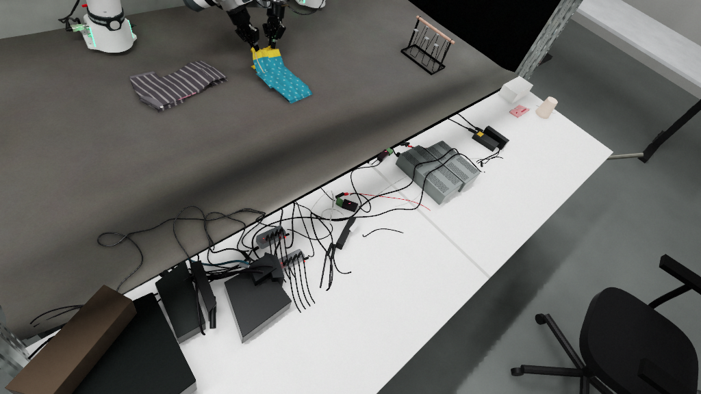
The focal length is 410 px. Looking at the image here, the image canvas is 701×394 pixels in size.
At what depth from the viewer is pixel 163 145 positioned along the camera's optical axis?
1.424 metres

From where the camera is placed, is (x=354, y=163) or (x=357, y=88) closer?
(x=354, y=163)

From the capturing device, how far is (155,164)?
1.366 meters

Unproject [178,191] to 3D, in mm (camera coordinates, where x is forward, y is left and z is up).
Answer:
(1324, 551, 19)

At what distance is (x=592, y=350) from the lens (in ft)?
5.389

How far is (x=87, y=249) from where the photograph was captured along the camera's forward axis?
44.78 inches

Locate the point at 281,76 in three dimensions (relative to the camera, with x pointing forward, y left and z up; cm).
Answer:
(176.6, 29.4, 51.3)

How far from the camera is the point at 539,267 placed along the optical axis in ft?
8.157

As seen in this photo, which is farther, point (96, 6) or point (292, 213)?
point (96, 6)

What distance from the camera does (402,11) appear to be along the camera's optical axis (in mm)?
2483

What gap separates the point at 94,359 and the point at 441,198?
3.808ft

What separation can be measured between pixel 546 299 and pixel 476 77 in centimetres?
130.7

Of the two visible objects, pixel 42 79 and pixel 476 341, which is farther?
pixel 476 341

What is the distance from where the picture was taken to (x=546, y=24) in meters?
2.076

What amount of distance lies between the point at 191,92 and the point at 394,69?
3.248ft

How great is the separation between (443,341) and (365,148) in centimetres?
106.2

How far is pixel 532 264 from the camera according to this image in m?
2.488
